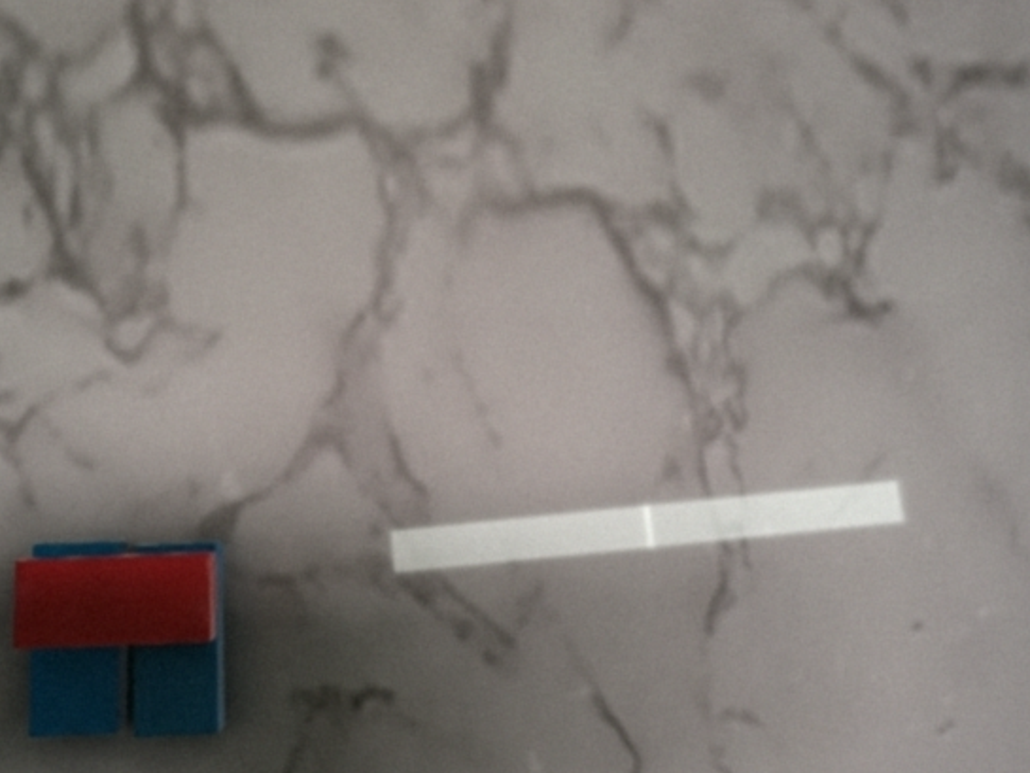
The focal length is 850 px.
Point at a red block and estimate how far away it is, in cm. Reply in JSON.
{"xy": [140, 607], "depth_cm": 18.8}
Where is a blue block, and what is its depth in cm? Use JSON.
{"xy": [180, 681], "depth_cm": 19.3}
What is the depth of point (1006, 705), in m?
0.205
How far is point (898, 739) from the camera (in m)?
0.203
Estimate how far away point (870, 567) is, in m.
0.207
